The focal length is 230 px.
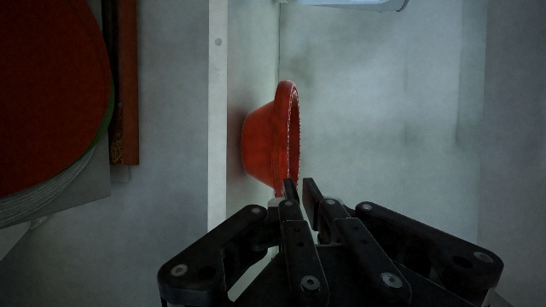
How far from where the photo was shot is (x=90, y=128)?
0.476m

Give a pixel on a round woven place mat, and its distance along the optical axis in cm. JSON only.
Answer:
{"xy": [37, 194], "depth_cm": 39.6}

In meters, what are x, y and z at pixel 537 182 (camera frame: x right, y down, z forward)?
(0.372, 0.040, 0.323)

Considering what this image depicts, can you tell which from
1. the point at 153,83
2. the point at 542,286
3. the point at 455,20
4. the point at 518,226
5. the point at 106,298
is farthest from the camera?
the point at 106,298

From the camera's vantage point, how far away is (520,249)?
0.346 metres

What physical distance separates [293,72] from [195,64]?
0.770ft

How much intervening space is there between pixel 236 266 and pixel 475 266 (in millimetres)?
93

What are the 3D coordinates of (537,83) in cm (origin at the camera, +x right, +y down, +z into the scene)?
(37.6, -9.9, 32.6)

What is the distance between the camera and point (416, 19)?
1.479 ft

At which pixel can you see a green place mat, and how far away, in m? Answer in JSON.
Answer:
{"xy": [111, 103], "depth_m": 0.528}

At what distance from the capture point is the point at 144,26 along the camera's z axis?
56.7 centimetres

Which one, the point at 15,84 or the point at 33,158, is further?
the point at 33,158

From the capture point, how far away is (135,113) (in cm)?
56.8

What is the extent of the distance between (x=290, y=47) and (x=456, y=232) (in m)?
0.503

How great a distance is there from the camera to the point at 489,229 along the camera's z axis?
0.410 m

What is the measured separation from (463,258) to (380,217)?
34 mm

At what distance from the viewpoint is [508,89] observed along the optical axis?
0.374m

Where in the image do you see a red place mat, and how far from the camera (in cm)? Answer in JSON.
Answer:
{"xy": [83, 11], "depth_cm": 46.0}

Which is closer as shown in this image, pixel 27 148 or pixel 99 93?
pixel 27 148

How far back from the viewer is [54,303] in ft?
2.116
